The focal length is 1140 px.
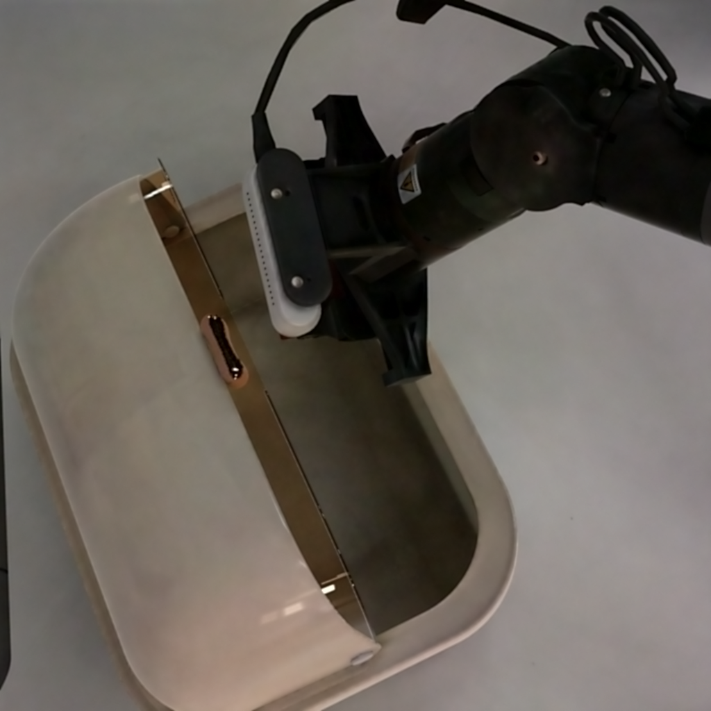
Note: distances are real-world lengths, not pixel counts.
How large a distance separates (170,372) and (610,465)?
1.202 feet

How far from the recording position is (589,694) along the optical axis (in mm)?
774

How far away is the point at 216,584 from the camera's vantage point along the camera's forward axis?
0.578 meters

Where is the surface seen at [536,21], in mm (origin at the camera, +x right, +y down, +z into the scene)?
(157, -290, 985)

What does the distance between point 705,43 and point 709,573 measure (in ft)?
1.469

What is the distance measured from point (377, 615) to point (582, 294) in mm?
293

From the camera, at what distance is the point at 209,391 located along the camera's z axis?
0.607m

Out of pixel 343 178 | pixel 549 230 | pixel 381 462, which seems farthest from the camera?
pixel 549 230

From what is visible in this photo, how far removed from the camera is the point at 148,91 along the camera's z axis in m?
1.007

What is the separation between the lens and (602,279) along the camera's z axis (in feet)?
2.911

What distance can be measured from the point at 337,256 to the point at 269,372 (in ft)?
1.118

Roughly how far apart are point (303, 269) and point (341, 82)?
1.570ft

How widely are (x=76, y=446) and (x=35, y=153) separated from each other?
43.5 cm

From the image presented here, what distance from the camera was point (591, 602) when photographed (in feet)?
2.615

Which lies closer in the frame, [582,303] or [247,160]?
[582,303]

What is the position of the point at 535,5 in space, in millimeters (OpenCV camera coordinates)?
(157, -305, 991)

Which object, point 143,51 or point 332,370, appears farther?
point 143,51

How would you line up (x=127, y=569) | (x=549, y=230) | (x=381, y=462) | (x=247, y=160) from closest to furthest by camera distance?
(x=127, y=569)
(x=381, y=462)
(x=549, y=230)
(x=247, y=160)

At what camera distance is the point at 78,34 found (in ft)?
3.414

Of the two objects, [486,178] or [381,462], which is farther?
[381,462]

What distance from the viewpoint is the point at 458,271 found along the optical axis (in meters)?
0.905

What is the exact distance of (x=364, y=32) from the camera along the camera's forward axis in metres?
1.003

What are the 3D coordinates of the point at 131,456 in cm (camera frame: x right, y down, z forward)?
(-12.1, 5.5, 61.3)
